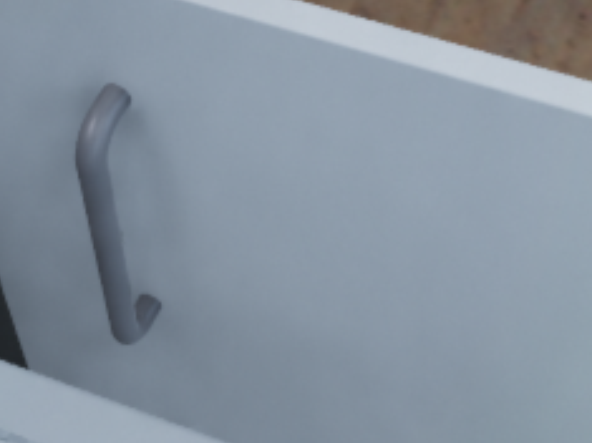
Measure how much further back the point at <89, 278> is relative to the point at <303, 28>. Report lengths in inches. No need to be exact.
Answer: 6 inches more distance.
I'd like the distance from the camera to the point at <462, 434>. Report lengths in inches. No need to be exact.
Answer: Roughly 18 inches.
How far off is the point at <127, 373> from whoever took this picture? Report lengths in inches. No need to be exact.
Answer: It's about 21 inches away.
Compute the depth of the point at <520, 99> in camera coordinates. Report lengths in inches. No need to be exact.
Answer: That's 12 inches.
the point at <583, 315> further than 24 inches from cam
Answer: no
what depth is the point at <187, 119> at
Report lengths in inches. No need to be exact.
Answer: Depth: 15 inches.
